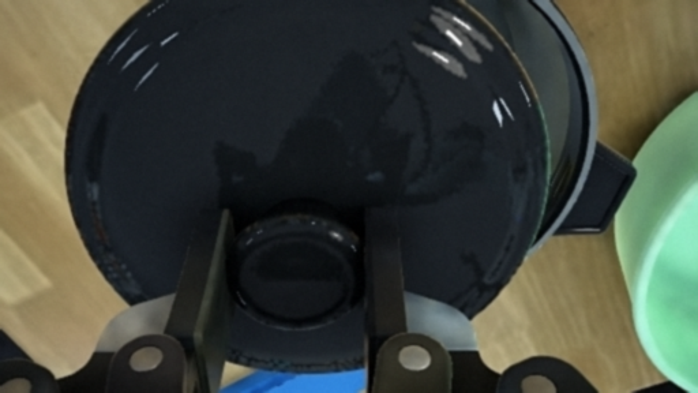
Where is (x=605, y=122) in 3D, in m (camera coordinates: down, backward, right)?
(-0.030, -0.265, 0.103)

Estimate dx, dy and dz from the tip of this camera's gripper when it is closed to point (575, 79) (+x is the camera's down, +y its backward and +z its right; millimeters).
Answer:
(-45, -47, 78)

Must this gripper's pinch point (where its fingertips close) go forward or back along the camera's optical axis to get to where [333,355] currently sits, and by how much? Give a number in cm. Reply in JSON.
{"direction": "forward", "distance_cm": 3.2}

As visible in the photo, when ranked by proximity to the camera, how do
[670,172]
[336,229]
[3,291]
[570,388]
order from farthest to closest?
[3,291], [670,172], [336,229], [570,388]

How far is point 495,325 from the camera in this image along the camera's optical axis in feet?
1.062

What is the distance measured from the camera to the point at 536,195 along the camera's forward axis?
0.159 m

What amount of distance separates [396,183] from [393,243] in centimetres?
1.9

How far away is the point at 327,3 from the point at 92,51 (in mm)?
144

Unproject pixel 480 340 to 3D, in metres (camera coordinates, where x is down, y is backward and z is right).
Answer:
(0.072, -0.329, 0.066)

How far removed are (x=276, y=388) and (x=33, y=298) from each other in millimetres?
121

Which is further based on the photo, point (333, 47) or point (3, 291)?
point (3, 291)

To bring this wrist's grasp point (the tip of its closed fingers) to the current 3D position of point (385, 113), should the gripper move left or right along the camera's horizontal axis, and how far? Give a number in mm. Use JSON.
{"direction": "right", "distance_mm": 18}

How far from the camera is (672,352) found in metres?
0.276

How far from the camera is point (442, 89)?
139 millimetres

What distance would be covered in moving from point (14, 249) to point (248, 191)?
0.194m

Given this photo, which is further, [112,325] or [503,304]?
[503,304]

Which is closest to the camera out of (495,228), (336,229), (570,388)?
(570,388)

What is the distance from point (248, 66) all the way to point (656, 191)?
169mm

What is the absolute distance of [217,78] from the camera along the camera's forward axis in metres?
0.137

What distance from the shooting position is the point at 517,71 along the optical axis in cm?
14.4

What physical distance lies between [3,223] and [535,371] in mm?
254

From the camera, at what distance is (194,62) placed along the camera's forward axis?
0.136m

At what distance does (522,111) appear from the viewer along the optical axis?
147 millimetres

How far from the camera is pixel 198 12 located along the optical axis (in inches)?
5.30

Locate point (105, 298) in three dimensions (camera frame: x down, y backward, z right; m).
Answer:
(0.047, -0.307, -0.113)

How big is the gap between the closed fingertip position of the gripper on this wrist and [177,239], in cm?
3.1

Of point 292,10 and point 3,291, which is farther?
point 3,291
